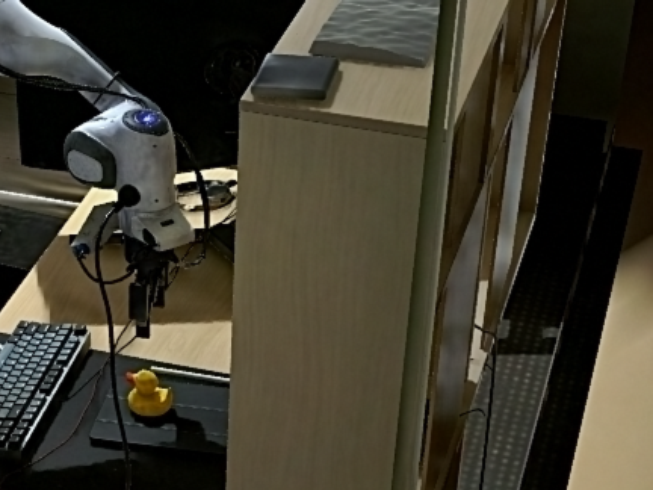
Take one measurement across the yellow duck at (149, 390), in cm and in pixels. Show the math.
Real size ≈ 7.1 cm
Edge pixels: (149, 370), (149, 415)
Size in pixels = 415 - 370 = 45 px
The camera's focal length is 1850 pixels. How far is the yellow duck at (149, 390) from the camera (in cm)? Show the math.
Distance = focal length × real size / size in pixels = 1850 × 7.1 / 45 = 291.9 cm
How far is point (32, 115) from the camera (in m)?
3.287
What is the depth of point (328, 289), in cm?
227.1
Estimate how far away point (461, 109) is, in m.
2.152
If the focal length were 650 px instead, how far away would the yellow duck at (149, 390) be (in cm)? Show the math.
Distance = focal length × real size / size in pixels = 650 × 7.1 / 45 = 102.6 cm
